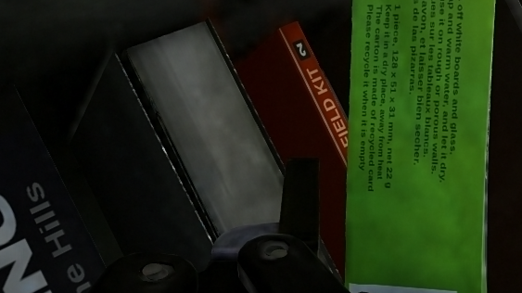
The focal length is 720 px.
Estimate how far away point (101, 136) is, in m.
0.278
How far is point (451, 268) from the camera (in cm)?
17.6
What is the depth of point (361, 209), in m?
0.179
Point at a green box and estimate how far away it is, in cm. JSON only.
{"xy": [416, 42], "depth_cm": 17.3}
